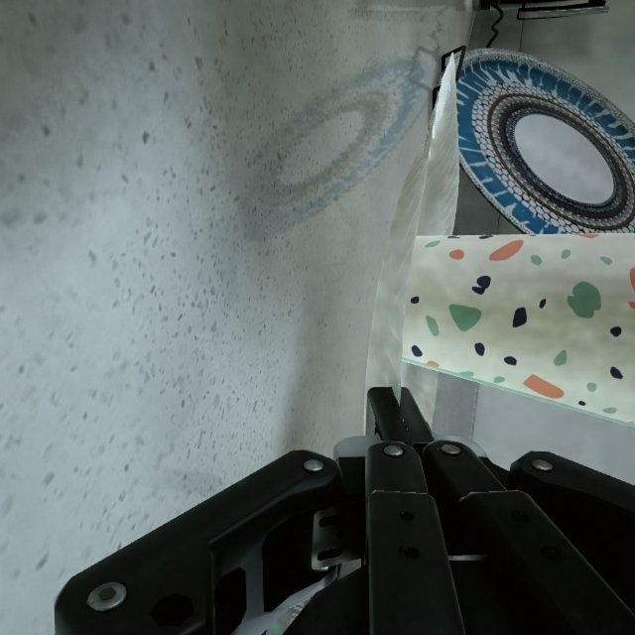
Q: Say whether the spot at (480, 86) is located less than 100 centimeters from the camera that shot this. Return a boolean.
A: True
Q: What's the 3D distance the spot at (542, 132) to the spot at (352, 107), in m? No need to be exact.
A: About 0.56 meters apart.
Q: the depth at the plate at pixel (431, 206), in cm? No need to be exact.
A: Close to 30 centimeters.
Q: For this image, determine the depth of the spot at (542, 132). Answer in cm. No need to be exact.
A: It's about 82 centimeters away.
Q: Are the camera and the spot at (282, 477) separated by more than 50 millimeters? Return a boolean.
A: True
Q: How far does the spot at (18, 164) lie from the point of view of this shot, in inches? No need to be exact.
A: It's 5 inches away.
